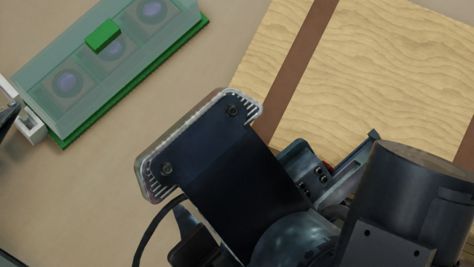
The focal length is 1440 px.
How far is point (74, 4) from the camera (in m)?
1.080
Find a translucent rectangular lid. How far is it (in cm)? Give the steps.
Pixel: (77, 96)
Edge pixels: (80, 16), (135, 79)
Apparent span = √((135 − 80)² + (79 − 16)²) = 84 px
True span ≈ 6.1 cm
Distance from the camera = focal length × true span / apparent span = 1440 × 6.1 / 84 = 104.6 cm
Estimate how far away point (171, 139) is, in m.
0.759
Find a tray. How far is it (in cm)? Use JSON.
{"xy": [30, 128], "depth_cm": 104.0}
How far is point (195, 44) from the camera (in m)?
1.063
